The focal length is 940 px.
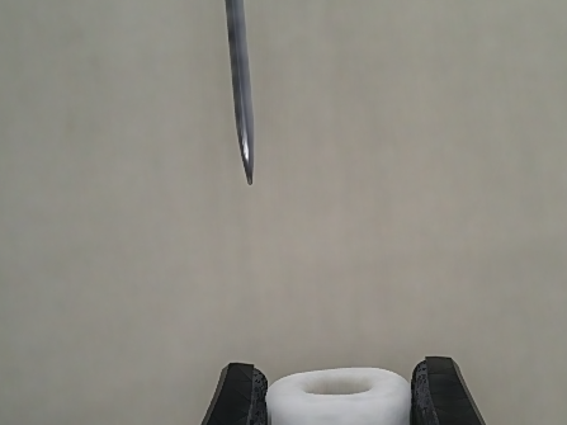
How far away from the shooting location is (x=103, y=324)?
177mm

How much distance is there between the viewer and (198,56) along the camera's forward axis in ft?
0.577

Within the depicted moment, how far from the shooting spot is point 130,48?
0.176m

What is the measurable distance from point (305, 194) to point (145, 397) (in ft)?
0.159

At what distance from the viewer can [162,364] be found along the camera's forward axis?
177 mm

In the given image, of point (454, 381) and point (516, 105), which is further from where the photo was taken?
point (516, 105)

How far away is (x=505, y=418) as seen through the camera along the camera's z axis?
17.4cm

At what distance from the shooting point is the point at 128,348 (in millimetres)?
177

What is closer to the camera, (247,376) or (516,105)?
(247,376)

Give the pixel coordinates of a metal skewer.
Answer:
[234, 38]

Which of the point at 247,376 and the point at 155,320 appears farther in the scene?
the point at 155,320

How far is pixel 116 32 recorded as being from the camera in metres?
0.177

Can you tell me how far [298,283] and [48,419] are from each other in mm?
53

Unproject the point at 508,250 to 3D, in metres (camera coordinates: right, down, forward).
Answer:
(0.042, 0.007, 0.174)

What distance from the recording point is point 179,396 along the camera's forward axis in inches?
6.95

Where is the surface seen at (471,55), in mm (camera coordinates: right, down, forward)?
(35, -29, 174)

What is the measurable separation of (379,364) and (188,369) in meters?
0.036

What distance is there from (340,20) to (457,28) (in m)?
0.022
